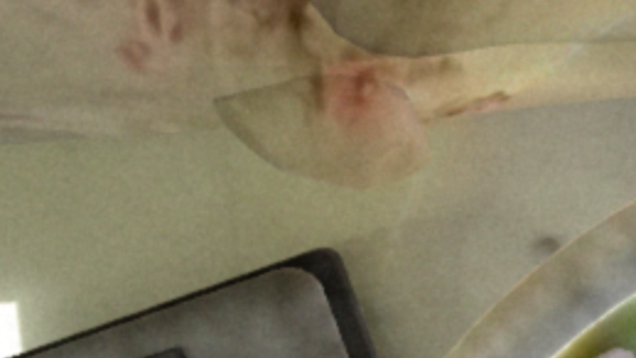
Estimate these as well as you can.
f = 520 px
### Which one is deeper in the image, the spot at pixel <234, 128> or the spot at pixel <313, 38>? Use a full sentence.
For the spot at pixel <313, 38> versus the spot at pixel <234, 128>, the deeper object is the spot at pixel <234, 128>.

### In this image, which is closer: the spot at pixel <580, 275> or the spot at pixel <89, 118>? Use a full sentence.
Of the spot at pixel <580, 275> and the spot at pixel <89, 118>, nearest the camera position is the spot at pixel <580, 275>.

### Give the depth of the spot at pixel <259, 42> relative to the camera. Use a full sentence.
The spot at pixel <259, 42> has a depth from the camera of 30.6 cm.

